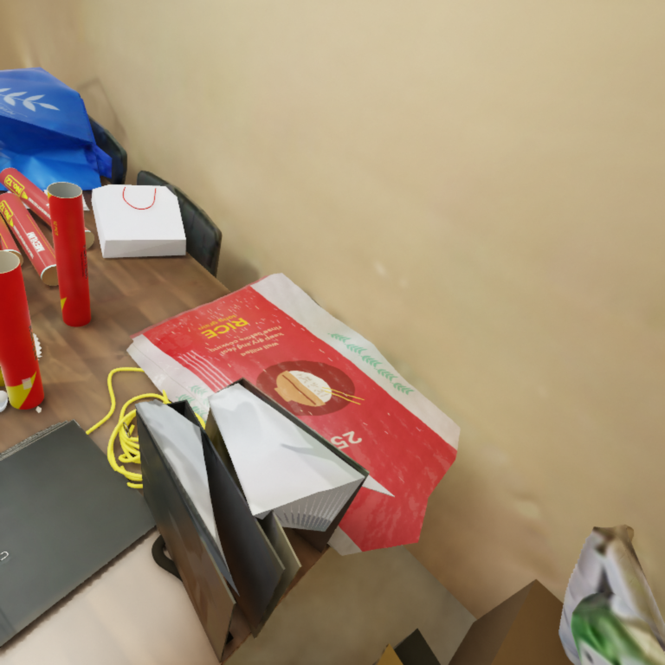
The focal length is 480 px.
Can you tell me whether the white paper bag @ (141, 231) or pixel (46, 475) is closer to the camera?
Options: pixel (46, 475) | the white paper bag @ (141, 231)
pixel (46, 475)
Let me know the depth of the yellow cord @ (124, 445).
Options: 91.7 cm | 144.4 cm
91.7 cm
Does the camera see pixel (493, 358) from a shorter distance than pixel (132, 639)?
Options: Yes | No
No
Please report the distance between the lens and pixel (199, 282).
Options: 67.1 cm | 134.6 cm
134.6 cm
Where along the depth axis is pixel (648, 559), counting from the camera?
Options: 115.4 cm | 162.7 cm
115.4 cm
